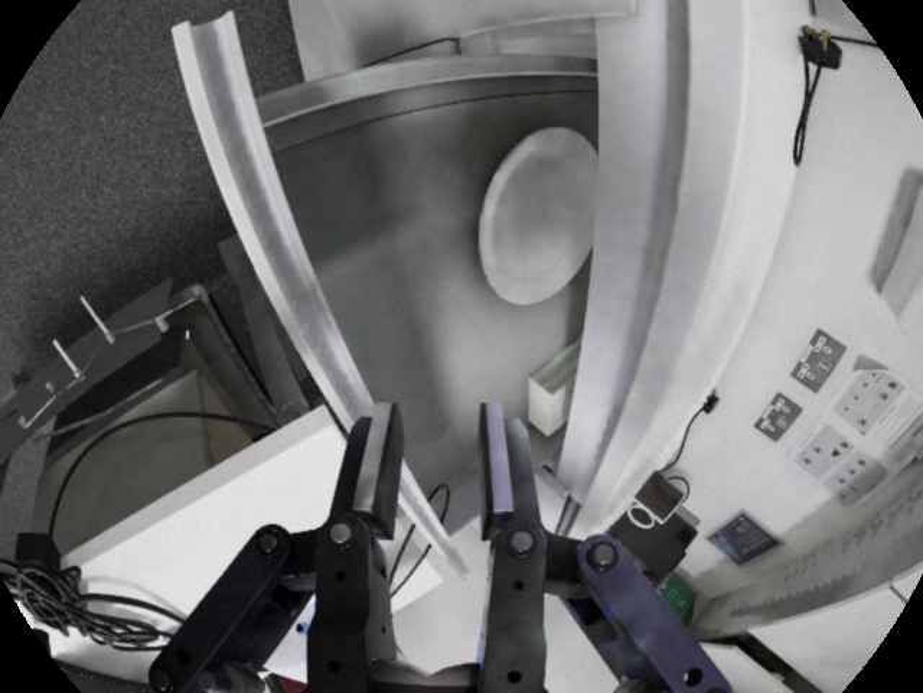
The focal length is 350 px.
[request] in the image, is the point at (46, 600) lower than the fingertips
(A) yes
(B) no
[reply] (A) yes
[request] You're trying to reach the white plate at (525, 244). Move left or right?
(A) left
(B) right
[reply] (B) right
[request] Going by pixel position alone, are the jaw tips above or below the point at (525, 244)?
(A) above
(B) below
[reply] (B) below
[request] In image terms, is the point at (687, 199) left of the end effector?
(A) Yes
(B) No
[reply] (B) No
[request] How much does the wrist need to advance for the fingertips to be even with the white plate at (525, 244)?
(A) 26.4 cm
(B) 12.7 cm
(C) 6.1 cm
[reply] (A) 26.4 cm
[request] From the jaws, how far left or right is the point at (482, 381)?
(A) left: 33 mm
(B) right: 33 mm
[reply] (B) right: 33 mm
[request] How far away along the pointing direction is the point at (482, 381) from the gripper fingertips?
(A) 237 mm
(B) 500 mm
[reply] (A) 237 mm
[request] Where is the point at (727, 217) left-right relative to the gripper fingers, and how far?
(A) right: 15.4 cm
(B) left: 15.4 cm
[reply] (A) right: 15.4 cm
